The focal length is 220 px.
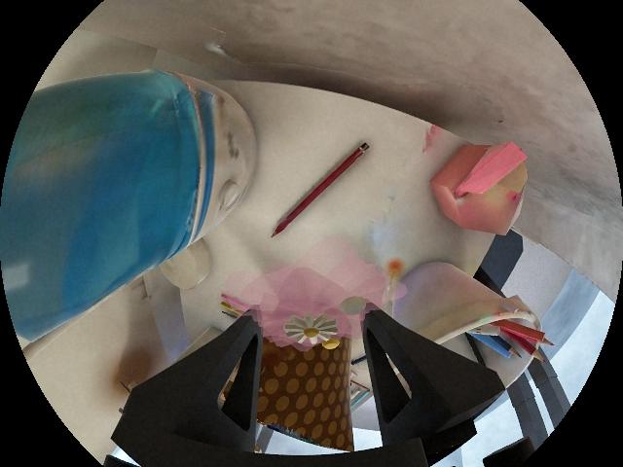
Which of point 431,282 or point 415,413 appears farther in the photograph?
point 431,282

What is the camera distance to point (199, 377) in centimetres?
4.3

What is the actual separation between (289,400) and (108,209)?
0.21m

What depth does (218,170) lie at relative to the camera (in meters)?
0.17

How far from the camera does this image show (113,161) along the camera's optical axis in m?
0.08

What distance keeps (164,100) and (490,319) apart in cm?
26.3

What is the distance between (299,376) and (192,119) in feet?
0.81

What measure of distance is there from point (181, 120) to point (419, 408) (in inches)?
7.54

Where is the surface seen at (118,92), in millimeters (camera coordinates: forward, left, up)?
(74, 121, 88)

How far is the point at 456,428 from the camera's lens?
3.4cm

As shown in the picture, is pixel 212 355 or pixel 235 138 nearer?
pixel 212 355

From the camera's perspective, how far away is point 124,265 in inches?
4.17

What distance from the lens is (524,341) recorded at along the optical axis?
10.5cm

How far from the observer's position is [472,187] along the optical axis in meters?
0.13

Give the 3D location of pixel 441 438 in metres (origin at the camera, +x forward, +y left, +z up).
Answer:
(0.033, -0.037, -0.058)

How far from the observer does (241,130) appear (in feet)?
0.64

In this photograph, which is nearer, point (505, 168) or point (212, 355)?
point (212, 355)
